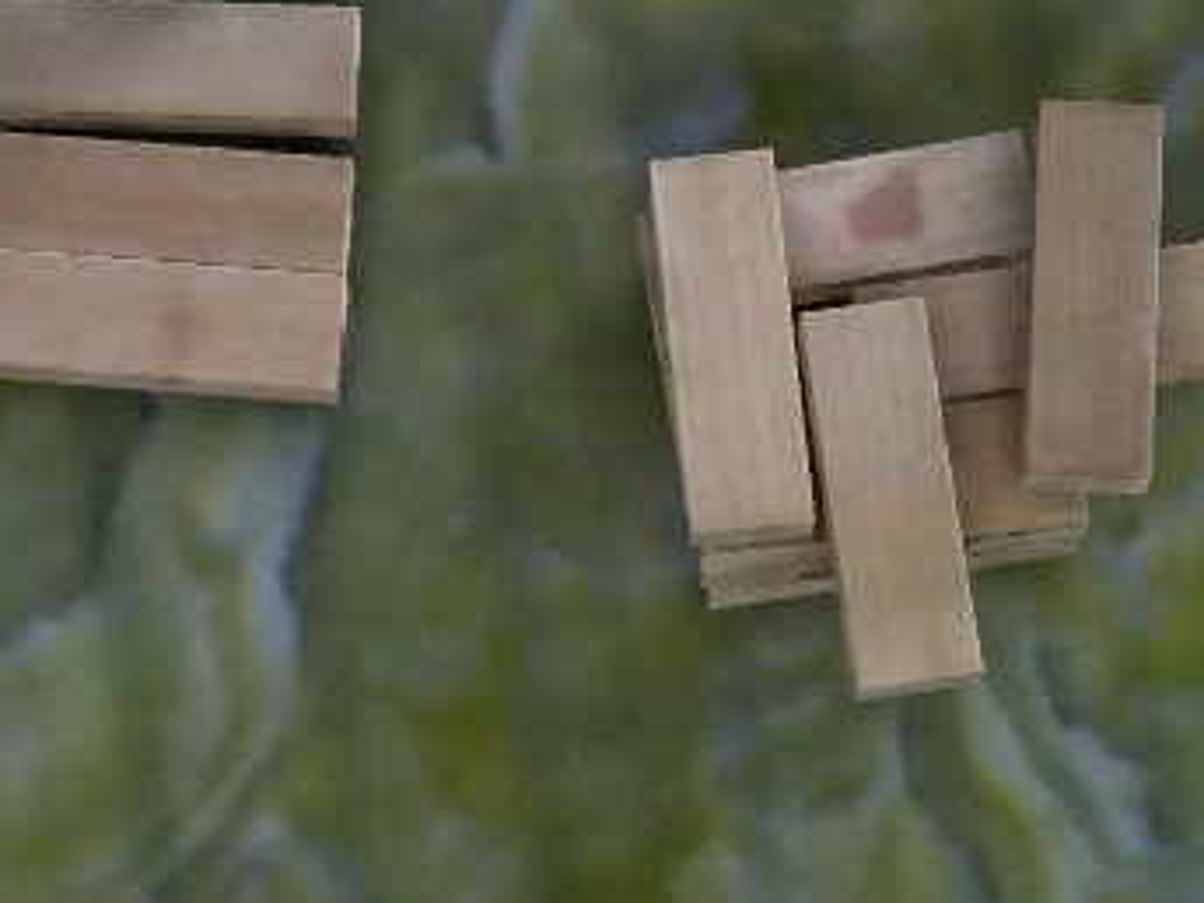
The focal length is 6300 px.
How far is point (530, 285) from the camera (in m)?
1.291
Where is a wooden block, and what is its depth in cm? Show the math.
Location: (1072, 260)
Opposite edges: (1085, 493), (1099, 101)
Size in pixels = sqrt((1099 - 1085)^2 + (493 - 101)^2) = 392 px
Physical size: about 7.7 cm
Distance = focal length * physical size / size in pixels = 6300 * 7.7 / 392 = 123.8 cm
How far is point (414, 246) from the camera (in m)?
1.294
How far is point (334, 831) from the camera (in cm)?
126.8
